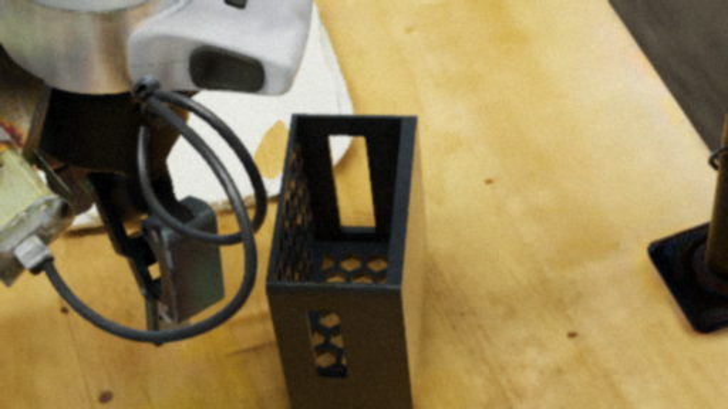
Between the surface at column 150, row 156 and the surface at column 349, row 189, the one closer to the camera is the surface at column 150, row 156.
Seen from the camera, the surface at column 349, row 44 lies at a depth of 1211 mm.
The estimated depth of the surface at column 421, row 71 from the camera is 1188 mm.
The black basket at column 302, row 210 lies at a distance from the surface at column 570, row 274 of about 187 mm.
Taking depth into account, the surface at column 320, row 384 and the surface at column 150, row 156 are 322 mm apart.
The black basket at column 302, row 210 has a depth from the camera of 1017 mm.
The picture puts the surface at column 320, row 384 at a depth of 986 mm.
